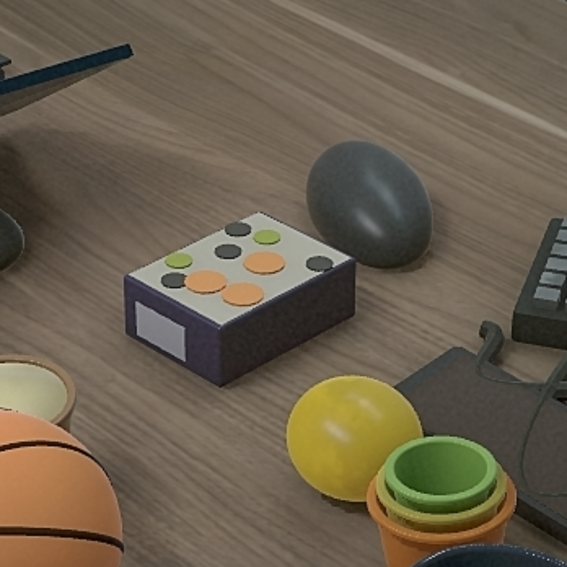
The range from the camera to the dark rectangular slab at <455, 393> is 1122 mm.
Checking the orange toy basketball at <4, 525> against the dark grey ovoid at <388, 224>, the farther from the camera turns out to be the dark grey ovoid.
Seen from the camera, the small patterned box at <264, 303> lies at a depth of 1144 mm.
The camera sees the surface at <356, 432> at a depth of 1031 mm.
